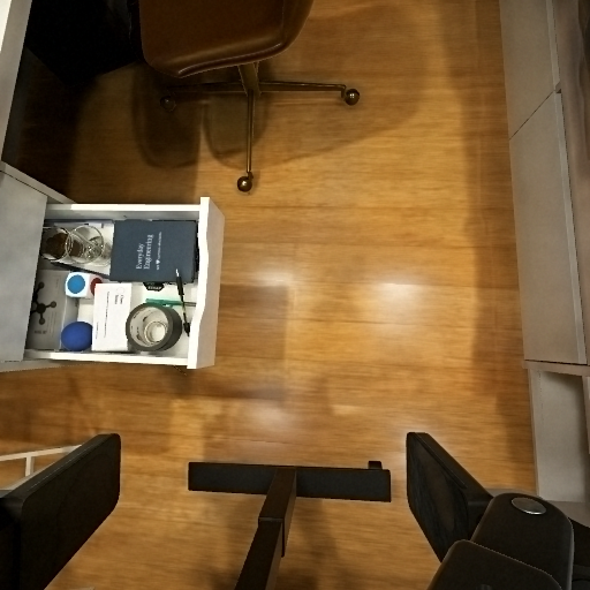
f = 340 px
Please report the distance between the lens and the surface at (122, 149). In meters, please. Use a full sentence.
From the lens, the surface at (122, 149) is about 1.359 m away.
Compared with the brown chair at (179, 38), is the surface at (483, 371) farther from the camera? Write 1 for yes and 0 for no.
1
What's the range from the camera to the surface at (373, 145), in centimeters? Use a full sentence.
The camera sees the surface at (373, 145) at a depth of 126.4 cm.
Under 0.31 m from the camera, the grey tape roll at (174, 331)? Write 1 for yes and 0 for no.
0
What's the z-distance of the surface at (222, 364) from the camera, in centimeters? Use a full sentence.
Relative to the camera, the surface at (222, 364) sits at a depth of 120.1 cm.
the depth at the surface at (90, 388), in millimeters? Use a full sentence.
The surface at (90, 388) is at a depth of 1233 mm.
